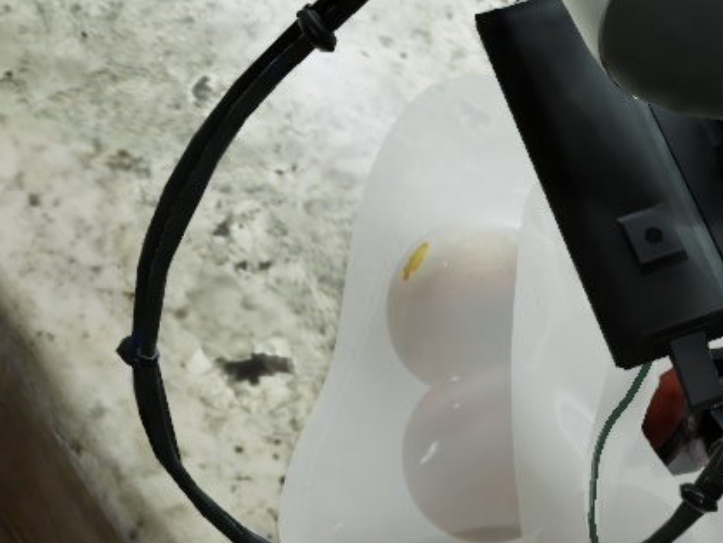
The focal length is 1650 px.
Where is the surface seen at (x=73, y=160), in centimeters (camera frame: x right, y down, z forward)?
(-12.4, -4.8, 70.9)

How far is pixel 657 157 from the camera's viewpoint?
50.1cm

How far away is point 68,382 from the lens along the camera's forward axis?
0.648 meters

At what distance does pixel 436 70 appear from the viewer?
801 mm

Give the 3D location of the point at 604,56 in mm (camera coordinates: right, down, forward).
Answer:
(61, -54, 413)

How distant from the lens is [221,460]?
0.646 m

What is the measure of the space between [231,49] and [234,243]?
0.112 metres

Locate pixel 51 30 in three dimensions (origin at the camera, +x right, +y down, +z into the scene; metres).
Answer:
(-0.140, -0.109, 0.747)

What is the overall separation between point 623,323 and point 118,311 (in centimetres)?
26.0

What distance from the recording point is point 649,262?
48.0 cm

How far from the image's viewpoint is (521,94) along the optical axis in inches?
20.63

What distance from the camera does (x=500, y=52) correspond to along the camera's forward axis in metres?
0.534

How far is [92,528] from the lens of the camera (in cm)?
71.5

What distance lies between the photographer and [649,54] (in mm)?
402

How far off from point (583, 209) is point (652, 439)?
18.9 centimetres
